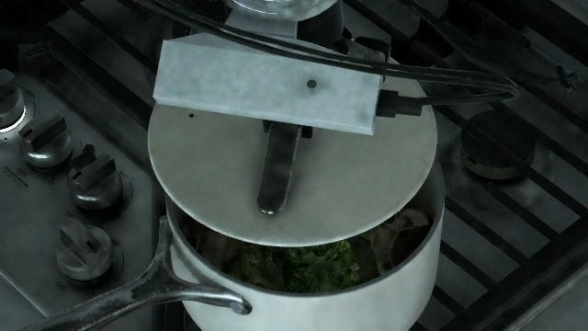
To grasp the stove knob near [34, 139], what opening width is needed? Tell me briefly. That'd be about 0.04 m.
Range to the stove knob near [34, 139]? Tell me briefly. That's 1.60 m.
